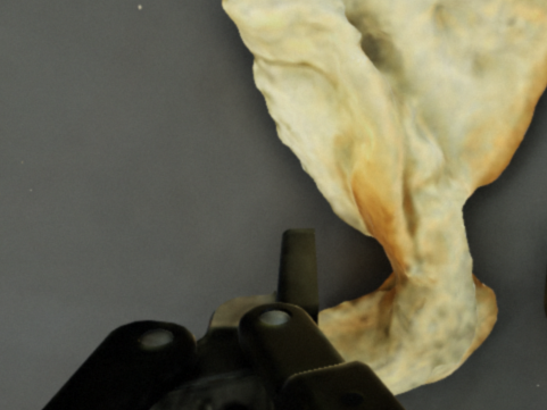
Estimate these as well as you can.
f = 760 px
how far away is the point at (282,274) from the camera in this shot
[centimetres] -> 14.2 cm
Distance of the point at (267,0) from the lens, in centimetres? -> 15.1 cm
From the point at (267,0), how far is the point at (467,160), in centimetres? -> 5.6 cm
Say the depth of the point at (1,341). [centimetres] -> 20.1 cm
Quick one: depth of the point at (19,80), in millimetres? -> 175 mm
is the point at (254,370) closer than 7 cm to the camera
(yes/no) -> no
